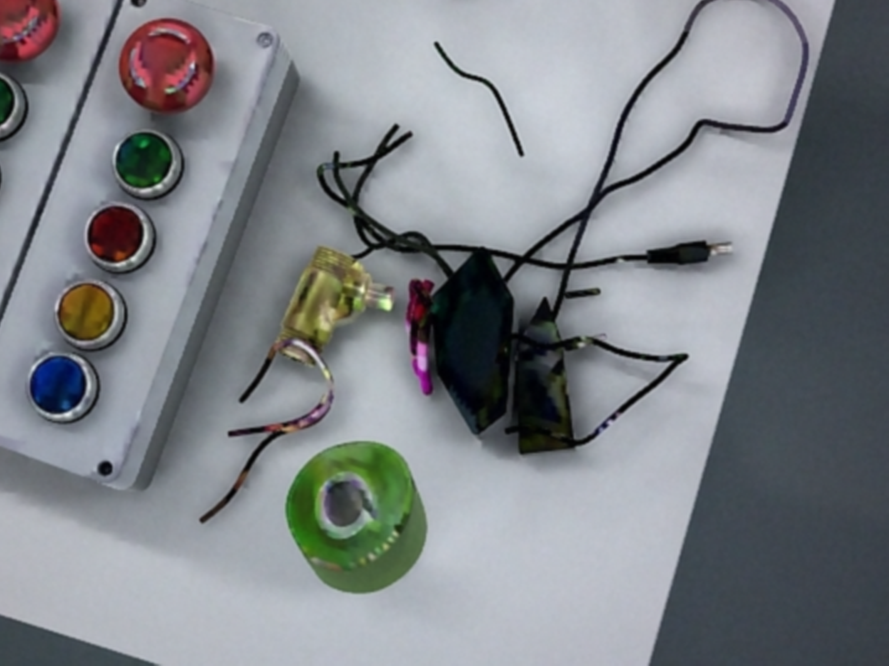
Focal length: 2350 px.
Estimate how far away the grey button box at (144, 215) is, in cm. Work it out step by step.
True size ≈ 20.4 cm
Edges: (52, 466), (220, 10)
Apparent size = √((220 - 52)² + (466 - 10)²) = 486 px
Depth = focal length · true size / apparent size = 2350 · 20.4 / 486 = 98.6 cm
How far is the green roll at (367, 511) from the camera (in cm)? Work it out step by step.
True size ≈ 5.3 cm
Edges: (298, 546), (415, 488)
Apparent size = √((415 - 298)² + (546 - 488)²) = 131 px
Depth = focal length · true size / apparent size = 2350 · 5.3 / 131 = 95.1 cm
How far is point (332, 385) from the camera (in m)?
1.009
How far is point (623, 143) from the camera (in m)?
1.026
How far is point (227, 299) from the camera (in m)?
1.039
